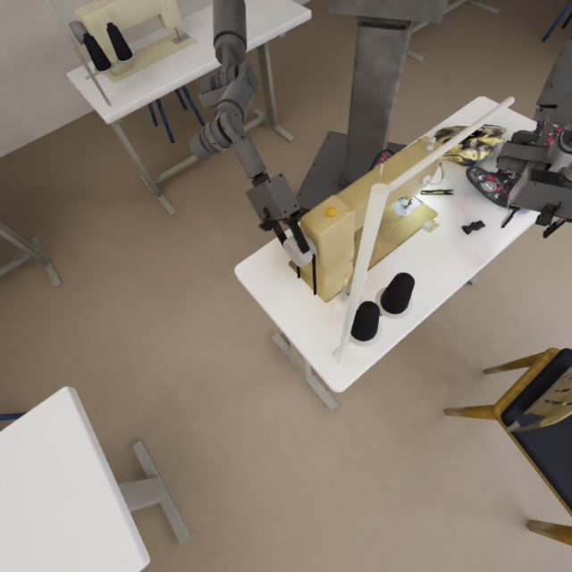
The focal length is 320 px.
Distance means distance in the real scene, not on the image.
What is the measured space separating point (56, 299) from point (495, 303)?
7.809 feet

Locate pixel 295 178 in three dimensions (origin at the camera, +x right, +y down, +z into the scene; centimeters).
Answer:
(6.2, -70.9, 213.1)

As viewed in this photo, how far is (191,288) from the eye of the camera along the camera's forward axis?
1817 mm

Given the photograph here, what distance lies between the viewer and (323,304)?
3.024ft

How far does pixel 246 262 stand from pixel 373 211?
727 mm

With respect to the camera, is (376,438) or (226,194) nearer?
(376,438)

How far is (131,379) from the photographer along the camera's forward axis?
1607 mm

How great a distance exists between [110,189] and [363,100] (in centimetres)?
183.5

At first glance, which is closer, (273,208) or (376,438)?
(273,208)

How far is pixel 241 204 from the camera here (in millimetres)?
2069

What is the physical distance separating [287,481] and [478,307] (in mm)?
1225

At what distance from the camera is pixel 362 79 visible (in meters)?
1.092

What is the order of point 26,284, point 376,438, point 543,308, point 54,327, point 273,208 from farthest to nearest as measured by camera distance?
point 26,284 > point 54,327 > point 543,308 > point 376,438 > point 273,208

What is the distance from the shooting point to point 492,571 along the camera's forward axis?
116.8 centimetres

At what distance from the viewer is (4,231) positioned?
1667 mm

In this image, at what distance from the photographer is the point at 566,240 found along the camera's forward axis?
1.750 meters

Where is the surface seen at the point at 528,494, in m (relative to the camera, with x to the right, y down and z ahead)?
(0.945, 0.813, 1.261)
